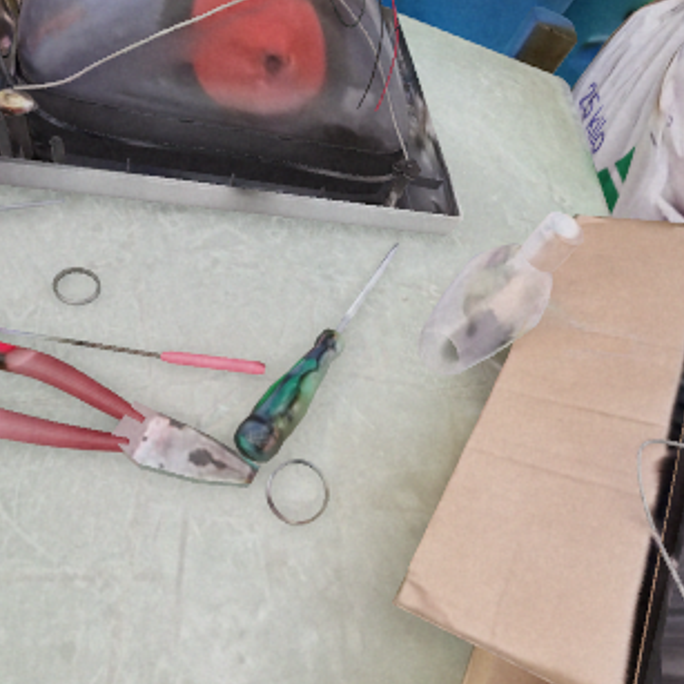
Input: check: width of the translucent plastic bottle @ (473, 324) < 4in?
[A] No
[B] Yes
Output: B
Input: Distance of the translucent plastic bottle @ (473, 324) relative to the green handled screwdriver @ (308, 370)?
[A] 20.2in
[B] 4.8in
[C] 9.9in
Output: B
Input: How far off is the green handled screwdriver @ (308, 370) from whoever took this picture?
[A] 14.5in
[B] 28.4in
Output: A
